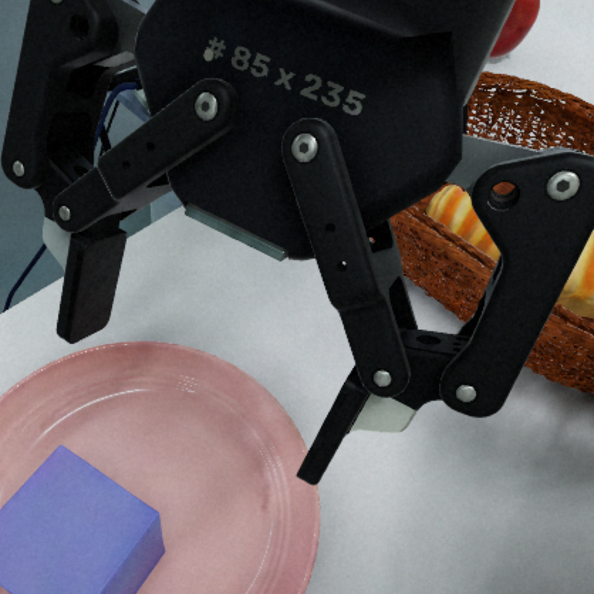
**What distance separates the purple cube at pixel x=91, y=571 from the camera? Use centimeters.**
Close to 19.6 centimetres.

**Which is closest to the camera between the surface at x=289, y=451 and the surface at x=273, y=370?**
The surface at x=289, y=451, it seems.

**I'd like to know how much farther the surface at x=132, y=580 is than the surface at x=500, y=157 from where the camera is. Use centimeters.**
10.7 centimetres farther.

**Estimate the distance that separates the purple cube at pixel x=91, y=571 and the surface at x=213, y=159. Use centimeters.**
I'd say 17.2 centimetres.

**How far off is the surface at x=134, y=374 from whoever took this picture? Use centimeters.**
32.2 centimetres from the camera.

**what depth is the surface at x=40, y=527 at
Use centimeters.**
Maybe 20.3 centimetres.

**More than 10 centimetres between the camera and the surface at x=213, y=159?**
Yes

